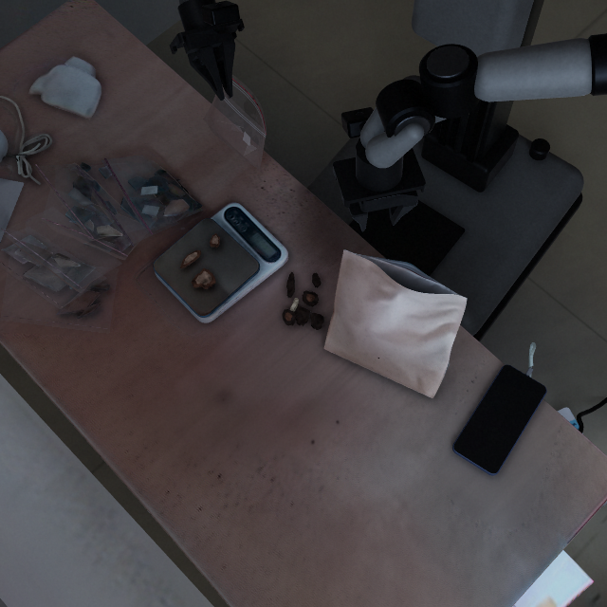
Operator: Find the distance between the digital kitchen scale at 252,248 and the camera.
[A] 150 centimeters [B] 38 centimeters [C] 75 centimeters
Robot: [A] 150 centimeters
Operator: camera to the filled zip bag at 143,184 distance pls
[A] 291 centimeters [B] 1069 centimeters [C] 558 centimeters [D] 152 centimeters
Robot: [D] 152 centimeters
Operator: Would you say the white tissue at 60,89 is behind the phone at 509,387, depth-wise, from the camera's view?
[A] No [B] Yes
Robot: [B] Yes
Operator: Estimate depth: point 416,230.
[A] 135 centimeters [B] 198 centimeters
Robot: [B] 198 centimeters
Operator: Estimate the camera's range to point 234,190.
[A] 705 centimeters [B] 156 centimeters [C] 1499 centimeters [D] 332 centimeters
Robot: [B] 156 centimeters
Operator: depth of point 22,101
[A] 164 centimeters [B] 64 centimeters [C] 103 centimeters [D] 261 centimeters
Robot: [A] 164 centimeters
Operator: What depth would a depth sensor at the camera report for point 437,318?
[A] 204 centimeters [B] 127 centimeters
Robot: [B] 127 centimeters
Operator: Where along the depth axis is point 527,589, counting from the camera?
[A] 129 centimeters [B] 61 centimeters [C] 14 centimeters [D] 29 centimeters
Robot: [A] 129 centimeters
